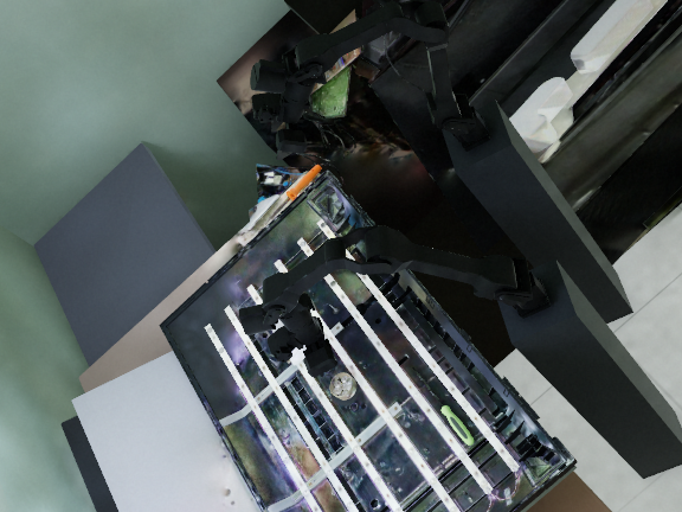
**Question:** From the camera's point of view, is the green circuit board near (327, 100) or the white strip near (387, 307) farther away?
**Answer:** the green circuit board

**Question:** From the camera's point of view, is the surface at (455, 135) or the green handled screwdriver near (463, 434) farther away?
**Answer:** the surface at (455, 135)

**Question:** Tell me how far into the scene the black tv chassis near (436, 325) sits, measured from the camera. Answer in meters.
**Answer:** 2.3 m

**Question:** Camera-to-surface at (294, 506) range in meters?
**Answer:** 2.2 m

